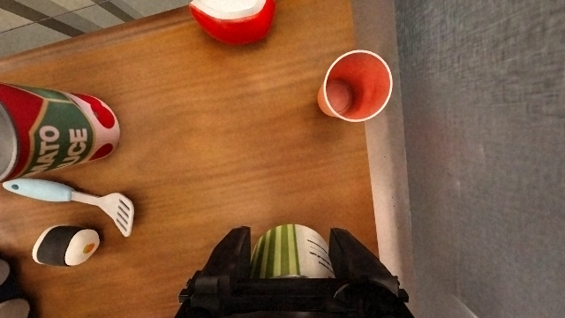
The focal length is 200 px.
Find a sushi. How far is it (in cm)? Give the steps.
Location: (75, 241)
Opposite edges: (66, 225), (66, 266)
Apparent size = 266 − 225 = 41 px
True size ≈ 3.5 cm
Distance = focal length × true size / apparent size = 200 × 3.5 / 41 = 17.1 cm
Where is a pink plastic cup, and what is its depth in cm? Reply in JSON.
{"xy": [346, 91], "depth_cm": 17.3}
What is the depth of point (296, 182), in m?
0.19
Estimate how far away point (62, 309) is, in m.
0.22
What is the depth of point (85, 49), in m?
0.17
